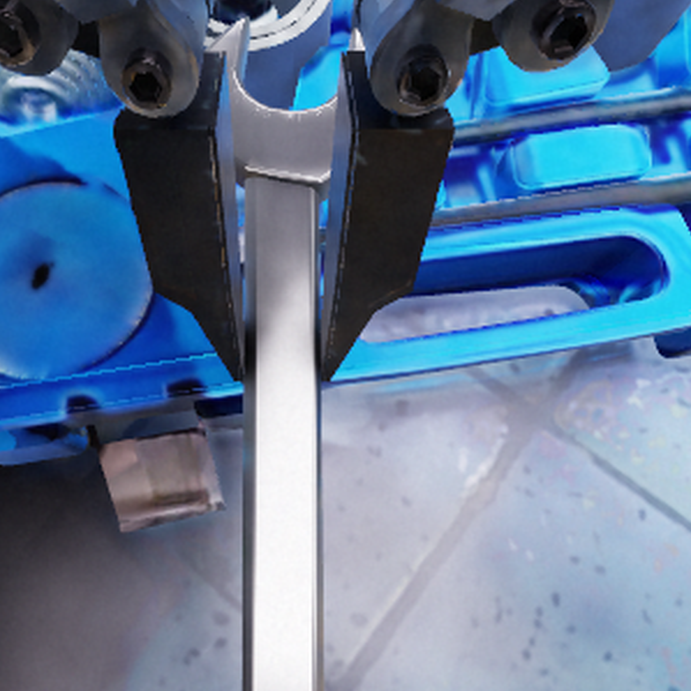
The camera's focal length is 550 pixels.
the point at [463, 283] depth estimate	0.26 metres
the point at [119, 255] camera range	0.22 metres
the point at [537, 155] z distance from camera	0.26 metres
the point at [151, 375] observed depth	0.20 metres
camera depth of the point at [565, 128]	0.28 metres
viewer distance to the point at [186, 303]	0.08 metres
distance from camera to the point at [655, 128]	0.29 metres
